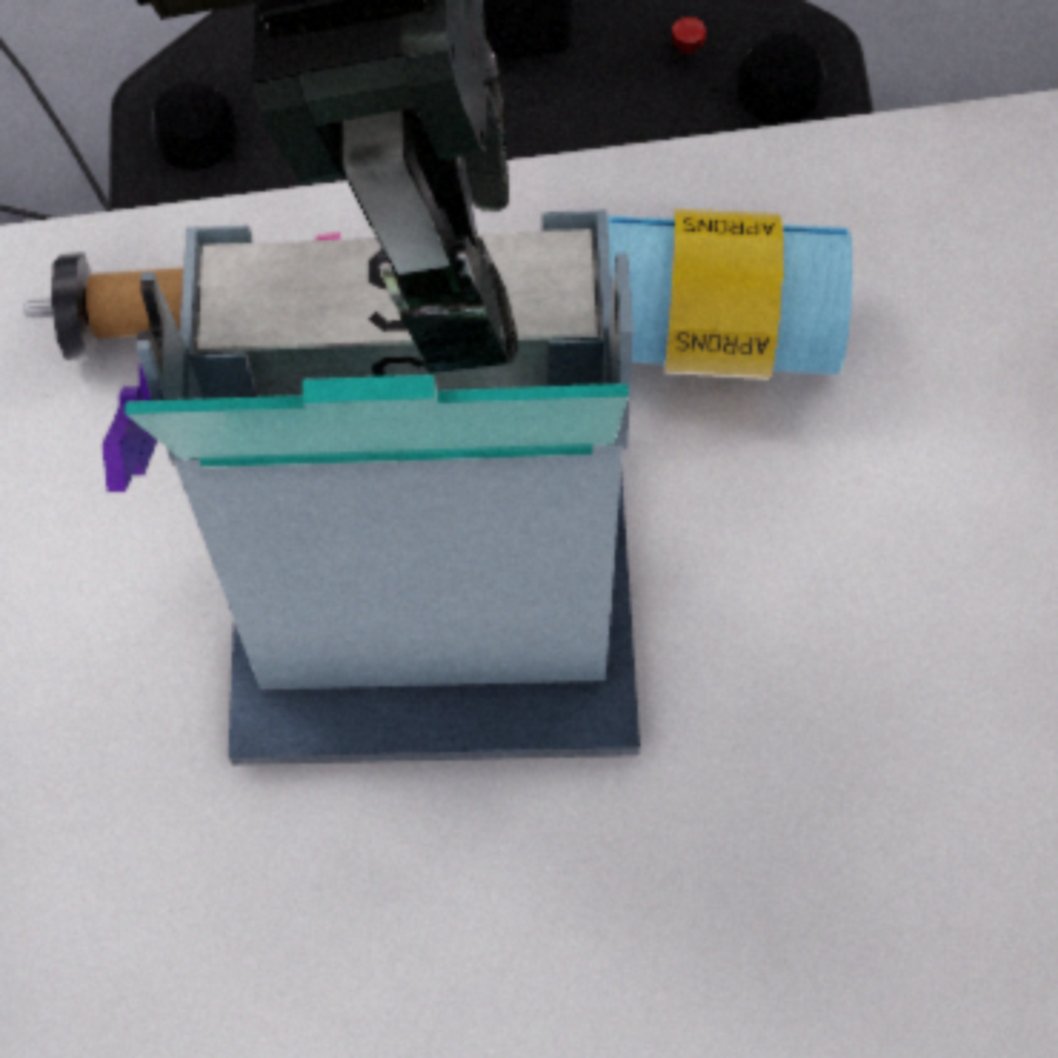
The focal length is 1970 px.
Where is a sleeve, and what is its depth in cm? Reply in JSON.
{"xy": [736, 270], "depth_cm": 87.3}
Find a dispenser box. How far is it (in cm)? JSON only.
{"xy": [376, 501], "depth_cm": 68.9}
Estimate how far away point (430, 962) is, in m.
0.813
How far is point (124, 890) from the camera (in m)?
0.837
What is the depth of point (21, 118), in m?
2.006
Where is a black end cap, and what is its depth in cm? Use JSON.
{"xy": [70, 335], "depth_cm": 92.9}
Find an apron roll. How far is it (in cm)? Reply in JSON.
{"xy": [804, 344], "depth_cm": 88.0}
